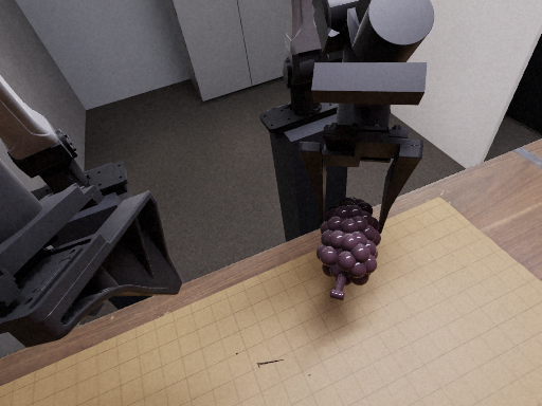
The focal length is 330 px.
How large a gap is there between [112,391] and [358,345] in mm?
295

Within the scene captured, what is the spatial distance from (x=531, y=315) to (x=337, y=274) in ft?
0.82

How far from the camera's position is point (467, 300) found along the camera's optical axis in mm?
412

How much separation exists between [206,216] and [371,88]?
1549 millimetres

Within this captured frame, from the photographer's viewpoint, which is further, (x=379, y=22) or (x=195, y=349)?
(x=195, y=349)

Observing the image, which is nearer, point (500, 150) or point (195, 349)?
point (195, 349)

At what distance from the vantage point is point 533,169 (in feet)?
1.80

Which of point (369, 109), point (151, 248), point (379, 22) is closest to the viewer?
point (151, 248)

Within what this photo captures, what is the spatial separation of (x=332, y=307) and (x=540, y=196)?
37.4 cm

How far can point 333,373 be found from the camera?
37.5 centimetres

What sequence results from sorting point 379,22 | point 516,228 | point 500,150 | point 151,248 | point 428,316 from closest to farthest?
point 151,248
point 379,22
point 428,316
point 516,228
point 500,150

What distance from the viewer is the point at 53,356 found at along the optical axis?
43.1 cm

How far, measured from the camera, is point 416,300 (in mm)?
420

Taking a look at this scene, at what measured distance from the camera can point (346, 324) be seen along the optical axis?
41.1cm

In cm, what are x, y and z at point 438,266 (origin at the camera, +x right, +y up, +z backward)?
(22.7, -8.7, -44.8)

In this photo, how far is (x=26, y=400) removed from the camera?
0.40 metres

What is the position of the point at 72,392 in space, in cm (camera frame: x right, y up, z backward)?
(-23.7, -22.7, -39.5)

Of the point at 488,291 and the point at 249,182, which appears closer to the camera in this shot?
the point at 488,291

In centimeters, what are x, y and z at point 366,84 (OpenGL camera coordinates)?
(7.9, 9.8, -27.3)

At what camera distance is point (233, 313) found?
1.439 feet

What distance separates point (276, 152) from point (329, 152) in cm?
46.0

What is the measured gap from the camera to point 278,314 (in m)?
0.43
